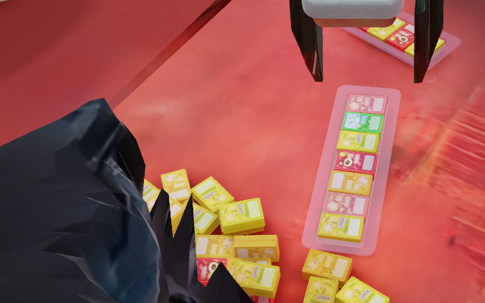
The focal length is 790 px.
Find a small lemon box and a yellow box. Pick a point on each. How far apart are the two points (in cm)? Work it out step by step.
Small lemon box: pixel (245, 219), depth ≈ 46.7 cm
Yellow box: pixel (249, 274), depth ≈ 44.1 cm
Offset across the image ≈ 2.9 cm
Depth offset = 46.7 − 44.1 = 2.6 cm
Total distance = √(offset across the image² + depth offset²) = √(2.9² + 2.6²) = 3.9 cm
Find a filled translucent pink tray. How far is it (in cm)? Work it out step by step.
Position in the image: (352, 118)
Edge pixels: (319, 163), (387, 174)
Size in the image = √((387 − 319)² + (174 − 163)²) = 69 px
Actual size ≈ 4.3 cm
Distance = focal length × actual size ÷ size in the image = 790 × 4.3 ÷ 69 = 49.2 cm
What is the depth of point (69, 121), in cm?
38.4
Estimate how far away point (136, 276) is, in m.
0.38
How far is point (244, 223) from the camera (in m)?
0.47
